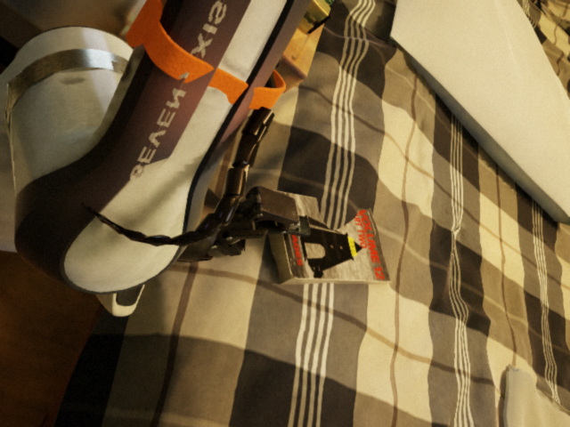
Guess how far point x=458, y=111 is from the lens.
98.3 centimetres
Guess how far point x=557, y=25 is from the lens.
155.6 centimetres
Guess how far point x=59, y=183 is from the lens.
25.0 centimetres
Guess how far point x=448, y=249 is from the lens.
82.6 centimetres
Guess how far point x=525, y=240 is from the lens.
105.9 centimetres
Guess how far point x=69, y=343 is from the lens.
100.7 centimetres
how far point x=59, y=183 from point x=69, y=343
86.4 centimetres
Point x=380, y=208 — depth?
71.5 centimetres
